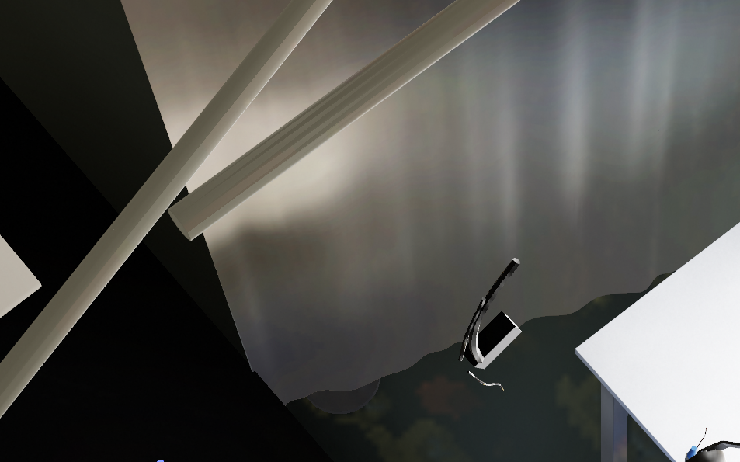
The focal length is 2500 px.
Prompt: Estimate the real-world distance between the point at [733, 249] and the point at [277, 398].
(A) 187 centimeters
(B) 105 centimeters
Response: B

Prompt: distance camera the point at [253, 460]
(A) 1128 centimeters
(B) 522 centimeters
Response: B

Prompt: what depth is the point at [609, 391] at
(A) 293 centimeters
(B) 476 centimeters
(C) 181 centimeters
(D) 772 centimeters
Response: B

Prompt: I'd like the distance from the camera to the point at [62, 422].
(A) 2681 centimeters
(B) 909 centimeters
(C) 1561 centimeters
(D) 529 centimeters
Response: D

